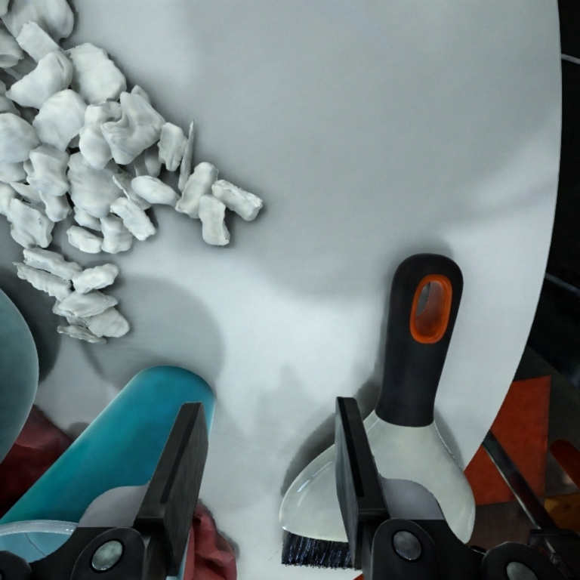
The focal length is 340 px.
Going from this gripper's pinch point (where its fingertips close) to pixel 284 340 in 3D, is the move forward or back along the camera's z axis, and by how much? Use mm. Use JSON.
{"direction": "forward", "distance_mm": 110}

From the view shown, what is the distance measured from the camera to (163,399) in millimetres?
196

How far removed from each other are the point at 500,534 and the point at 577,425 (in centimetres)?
63.4

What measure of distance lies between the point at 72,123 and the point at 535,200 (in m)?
0.236

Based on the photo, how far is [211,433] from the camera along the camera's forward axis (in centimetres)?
25.6

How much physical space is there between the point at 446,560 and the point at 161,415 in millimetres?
158

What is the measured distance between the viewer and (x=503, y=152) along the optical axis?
17.2 centimetres

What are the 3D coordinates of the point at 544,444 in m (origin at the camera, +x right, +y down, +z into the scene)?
(0.933, 0.567, 1.232)

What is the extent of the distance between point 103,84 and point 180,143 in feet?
0.135

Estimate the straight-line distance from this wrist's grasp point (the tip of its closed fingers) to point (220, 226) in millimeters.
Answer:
108

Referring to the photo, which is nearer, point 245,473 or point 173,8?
point 173,8

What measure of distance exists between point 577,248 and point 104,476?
120.6cm

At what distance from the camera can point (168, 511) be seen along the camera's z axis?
0.074 metres

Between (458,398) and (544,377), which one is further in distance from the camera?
(544,377)

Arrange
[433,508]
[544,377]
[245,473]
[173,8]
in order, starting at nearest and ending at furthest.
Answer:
[433,508]
[173,8]
[245,473]
[544,377]

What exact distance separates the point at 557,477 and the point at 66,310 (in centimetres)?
175.5

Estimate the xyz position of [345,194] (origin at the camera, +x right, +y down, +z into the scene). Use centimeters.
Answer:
(3.0, -5.2, 18.3)

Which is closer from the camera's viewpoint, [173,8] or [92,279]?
[173,8]

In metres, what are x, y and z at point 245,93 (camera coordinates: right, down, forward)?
(-0.022, -0.097, 0.165)

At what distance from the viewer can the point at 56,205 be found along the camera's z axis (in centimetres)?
17.4

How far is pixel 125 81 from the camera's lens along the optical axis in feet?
0.524

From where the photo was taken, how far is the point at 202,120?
0.559 ft

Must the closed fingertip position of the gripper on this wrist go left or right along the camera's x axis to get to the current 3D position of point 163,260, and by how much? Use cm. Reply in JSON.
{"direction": "left", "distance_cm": 7.0}

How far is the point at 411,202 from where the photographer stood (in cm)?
18.3

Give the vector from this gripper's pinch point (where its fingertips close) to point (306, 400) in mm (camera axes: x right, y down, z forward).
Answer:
(18, 36, 129)

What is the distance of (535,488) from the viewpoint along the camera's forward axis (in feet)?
4.346

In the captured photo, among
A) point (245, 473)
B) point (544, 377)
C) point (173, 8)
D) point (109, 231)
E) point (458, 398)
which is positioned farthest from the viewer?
point (544, 377)
